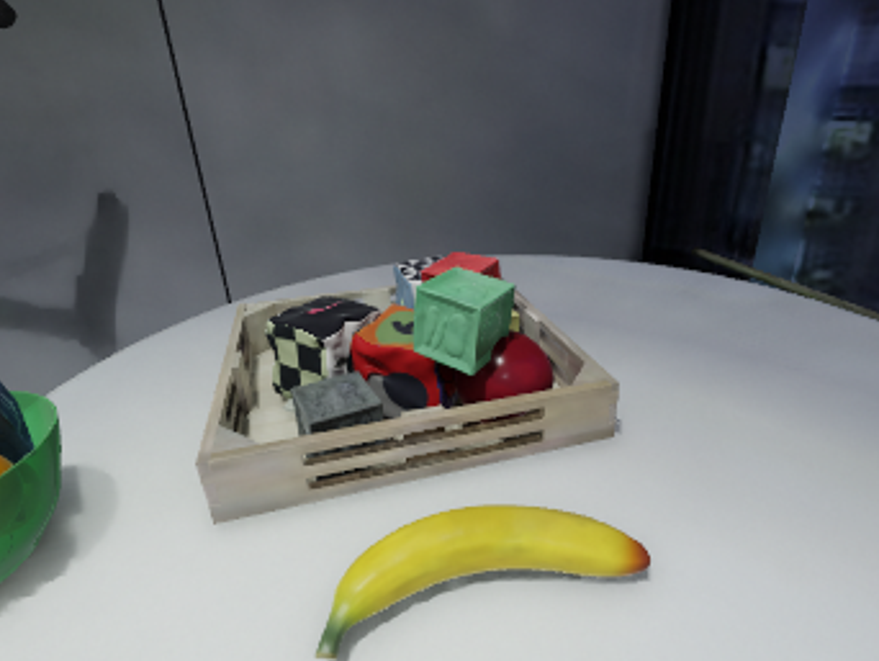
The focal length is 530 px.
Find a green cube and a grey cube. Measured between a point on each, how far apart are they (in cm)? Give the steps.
Green cube: pixel (466, 315), depth ≈ 36.0 cm
Grey cube: pixel (355, 399), depth ≈ 38.3 cm
Gap in the image plane ≈ 10.1 cm
Depth gap = 38.3 - 36.0 = 2.3 cm
Straight-line distance = √(gap in the image plane² + depth gap²) = √(10.1² + 2.3²) = 10.4 cm
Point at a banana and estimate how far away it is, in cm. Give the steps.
Position in the image: (425, 561)
Edges: (331, 602), (606, 523)
Size in the image = √((606 - 331)² + (602 - 523)²) = 286 px
Actual size ≈ 15.3 cm
Depth = focal length · actual size / size in the image = 530 · 15.3 / 286 = 28.4 cm
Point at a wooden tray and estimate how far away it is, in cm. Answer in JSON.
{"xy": [263, 477], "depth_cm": 34.5}
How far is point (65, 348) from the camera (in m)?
1.016
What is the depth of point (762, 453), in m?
0.398
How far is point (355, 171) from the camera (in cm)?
105.0
